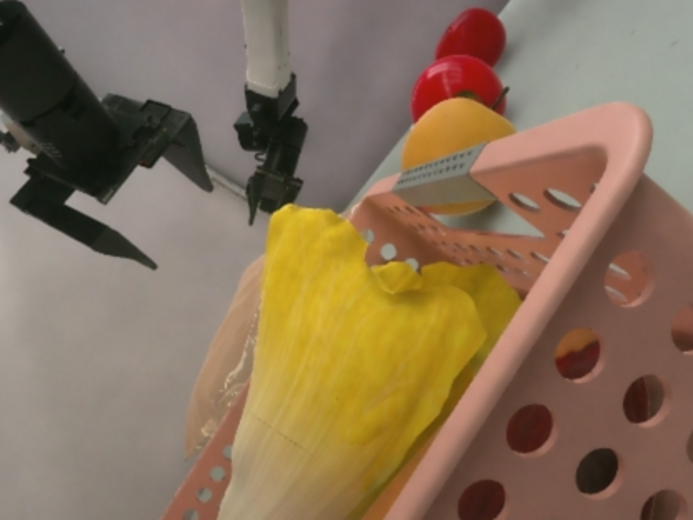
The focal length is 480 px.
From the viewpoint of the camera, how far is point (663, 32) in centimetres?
27.3

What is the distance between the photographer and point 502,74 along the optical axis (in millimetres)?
505

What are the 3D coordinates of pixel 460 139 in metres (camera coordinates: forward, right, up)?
(0.300, 0.069, 0.074)

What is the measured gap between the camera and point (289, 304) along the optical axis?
0.22 metres

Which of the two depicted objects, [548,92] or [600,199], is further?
[548,92]

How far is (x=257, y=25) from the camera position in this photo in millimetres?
627

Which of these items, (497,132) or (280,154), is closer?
(497,132)

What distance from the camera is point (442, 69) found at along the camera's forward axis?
39.5cm

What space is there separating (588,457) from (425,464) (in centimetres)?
7.4

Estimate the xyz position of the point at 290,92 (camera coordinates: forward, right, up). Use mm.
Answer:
(752, -91, 267)

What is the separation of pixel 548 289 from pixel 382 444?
0.13m

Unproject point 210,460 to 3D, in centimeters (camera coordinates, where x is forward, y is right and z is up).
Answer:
(27.3, -8.0, -11.8)

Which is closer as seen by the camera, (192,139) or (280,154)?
(192,139)

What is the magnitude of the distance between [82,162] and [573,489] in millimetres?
369

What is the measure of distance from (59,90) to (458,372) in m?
0.30

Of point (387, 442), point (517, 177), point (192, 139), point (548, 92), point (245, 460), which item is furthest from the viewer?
point (192, 139)

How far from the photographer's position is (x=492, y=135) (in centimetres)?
30.0

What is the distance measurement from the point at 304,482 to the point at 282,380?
42 mm

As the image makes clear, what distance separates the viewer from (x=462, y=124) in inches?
11.84

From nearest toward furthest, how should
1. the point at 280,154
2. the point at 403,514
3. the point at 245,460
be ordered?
the point at 403,514 → the point at 245,460 → the point at 280,154

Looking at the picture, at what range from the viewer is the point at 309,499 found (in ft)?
0.64

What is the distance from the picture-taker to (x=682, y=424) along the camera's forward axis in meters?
0.09

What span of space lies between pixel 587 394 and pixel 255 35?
669 mm
